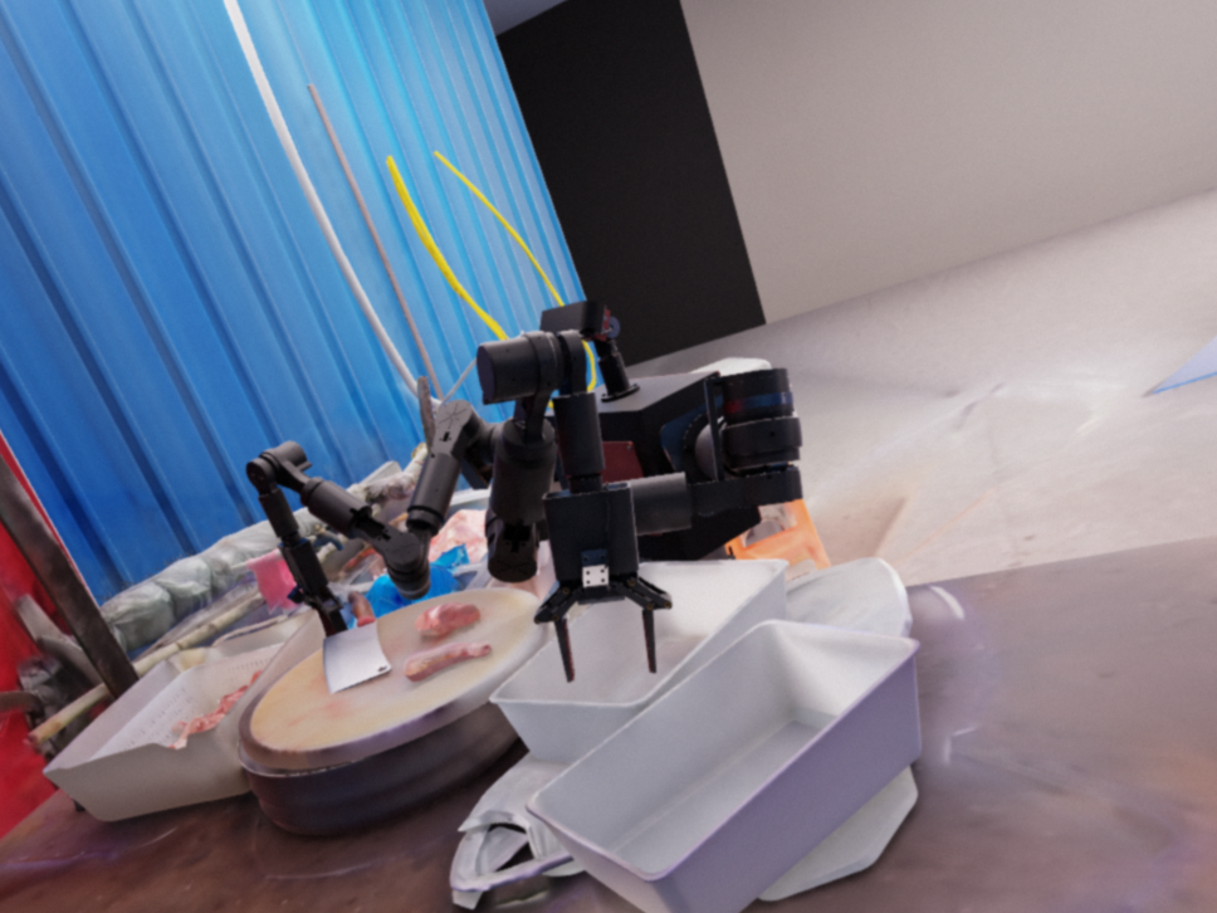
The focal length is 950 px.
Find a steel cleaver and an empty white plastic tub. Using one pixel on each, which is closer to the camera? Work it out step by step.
Steel cleaver: at (340, 662), depth ≈ 134.0 cm
Empty white plastic tub: at (763, 777), depth ≈ 92.7 cm
Depths: 92.7 < 134.0
Closer to the camera: empty white plastic tub
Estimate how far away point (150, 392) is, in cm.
221.0
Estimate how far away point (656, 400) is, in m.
1.45
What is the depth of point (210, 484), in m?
2.32
